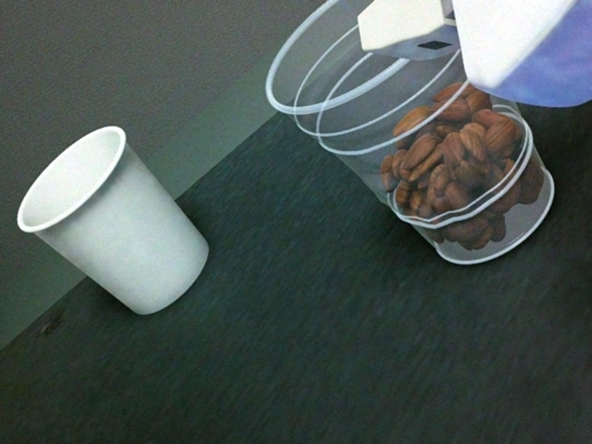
Query: What is the depth value of the point at [160, 292] in centimetres? A rough figure will do.
Result: Roughly 65 cm.
Query: How far do you reckon the point at [536, 76] is from the white paper cup at [141, 243] in centimetres? A rough figure will do.
Result: I get 38 cm.
Query: in the picture how much farther away the point at [445, 438] is than the point at [494, 7]
Measure in centimetres. A rough figure will do.
Result: Looks like 15 cm.
Query: Say which is more distant from the camera: the point at [536, 76] or the white paper cup at [141, 243].
Result: It's the white paper cup at [141, 243].
